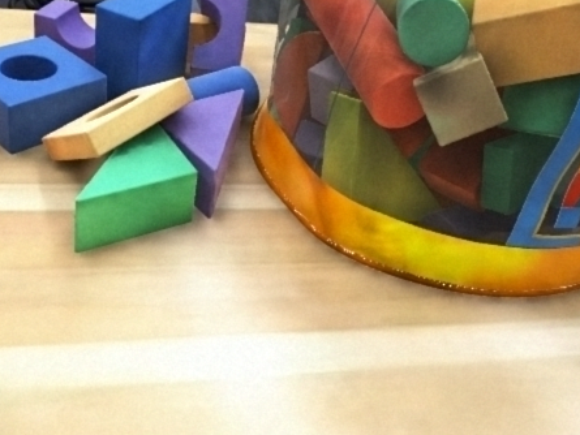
**Please report the distance between the lens and the blue block located at (20,84). Report lengths in cm. Just the number.**
48.7

**How far is it from the small green block located at (154,188) over to the surface at (197,322) (cm)? Just the number.**
8.2

**Assess if the tan block located at (128,121) is at a larger distance from the camera than the surface at (52,31).**
No

**Does the surface at (41,39) lie farther from the camera than the small green block located at (154,188)?**
Yes

**Work out how far the surface at (338,392) is from the camera's viewpoint. Report lengths in cm. Just the number.**
37.7

**Depth comparison between the surface at (297,405) and the surface at (188,274): which is farther?**
surface at (188,274)

**How far away from the viewer does the surface at (223,156) sit (cm)? Just the number.**
46.7

